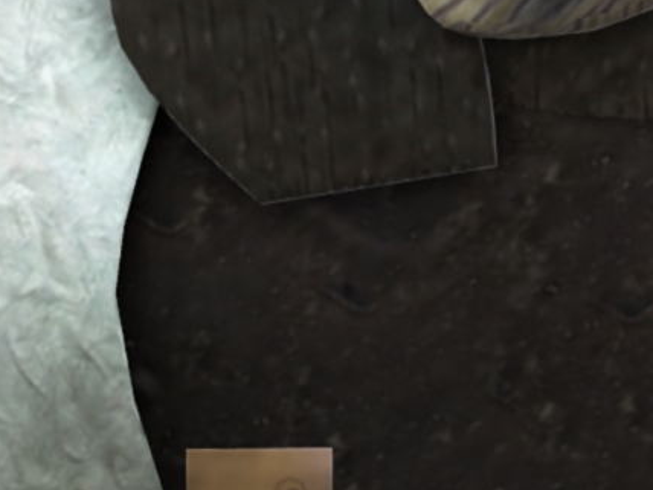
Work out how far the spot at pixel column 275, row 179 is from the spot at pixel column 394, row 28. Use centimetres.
5.0
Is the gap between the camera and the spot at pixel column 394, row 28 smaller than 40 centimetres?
Yes.
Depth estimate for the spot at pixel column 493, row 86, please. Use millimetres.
200
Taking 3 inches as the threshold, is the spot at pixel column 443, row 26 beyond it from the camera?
Yes.
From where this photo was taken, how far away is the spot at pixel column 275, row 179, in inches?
7.2
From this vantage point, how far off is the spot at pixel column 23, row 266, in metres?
0.186
